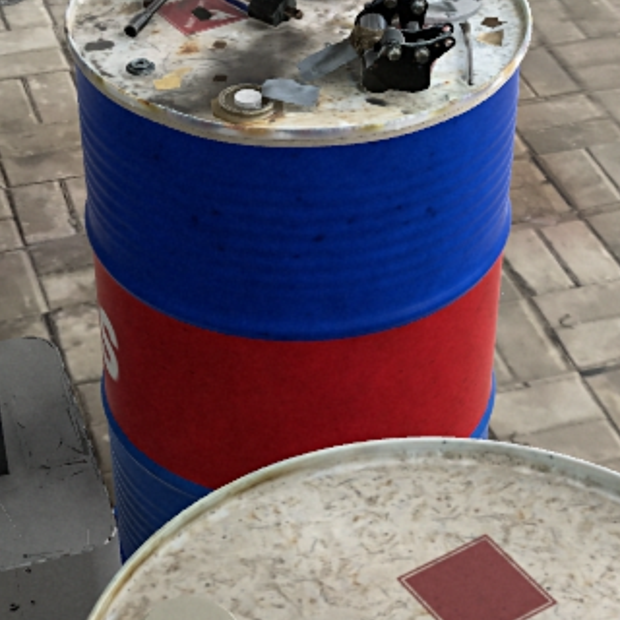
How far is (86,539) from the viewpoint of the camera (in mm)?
2300

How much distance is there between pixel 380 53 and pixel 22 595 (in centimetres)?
90.2

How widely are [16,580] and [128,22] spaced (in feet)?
2.518

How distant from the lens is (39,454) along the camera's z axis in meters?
2.439

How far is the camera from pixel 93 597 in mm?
2341

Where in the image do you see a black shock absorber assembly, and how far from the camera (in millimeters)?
(403, 64), 1988 millimeters

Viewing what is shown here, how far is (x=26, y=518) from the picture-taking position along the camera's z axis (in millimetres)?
2333

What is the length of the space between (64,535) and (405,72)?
809mm

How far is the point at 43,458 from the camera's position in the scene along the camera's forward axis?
7.979ft

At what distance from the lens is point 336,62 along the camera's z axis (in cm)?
203.6

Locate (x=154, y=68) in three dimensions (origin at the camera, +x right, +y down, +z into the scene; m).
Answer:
(-0.191, -0.295, 2.050)

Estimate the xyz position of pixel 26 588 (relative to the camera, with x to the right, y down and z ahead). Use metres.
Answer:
(-0.389, 0.381, 2.287)

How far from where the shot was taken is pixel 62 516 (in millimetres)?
2336

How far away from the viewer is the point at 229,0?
7.126 ft
